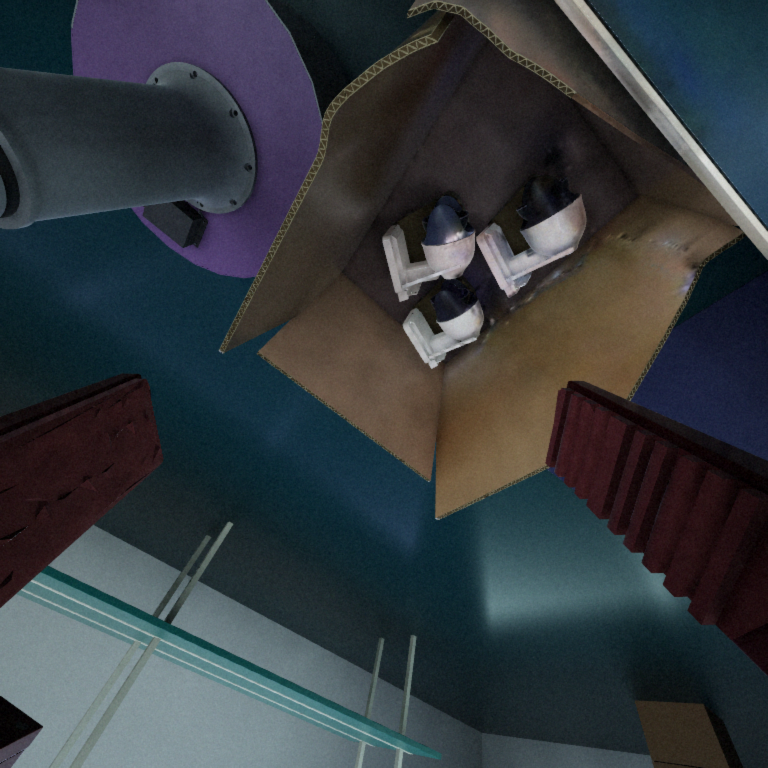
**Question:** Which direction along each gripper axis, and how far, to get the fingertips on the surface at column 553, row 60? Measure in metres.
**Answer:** 0.154 m to the right, 0.200 m up and 0.250 m forward

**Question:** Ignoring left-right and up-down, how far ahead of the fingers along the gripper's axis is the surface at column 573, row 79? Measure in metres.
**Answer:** 0.250 m

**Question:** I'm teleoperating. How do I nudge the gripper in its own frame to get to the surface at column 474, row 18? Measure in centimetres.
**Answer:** 8.6 cm to the right, 22.2 cm up and 24.6 cm forward

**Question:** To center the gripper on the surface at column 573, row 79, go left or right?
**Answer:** right

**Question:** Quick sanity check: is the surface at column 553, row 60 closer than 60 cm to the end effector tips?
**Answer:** yes

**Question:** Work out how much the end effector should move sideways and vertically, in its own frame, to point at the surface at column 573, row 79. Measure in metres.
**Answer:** 0.173 m to the right and 0.188 m up

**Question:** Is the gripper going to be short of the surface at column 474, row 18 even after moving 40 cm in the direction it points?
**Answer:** no

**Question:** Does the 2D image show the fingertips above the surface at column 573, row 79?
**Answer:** no

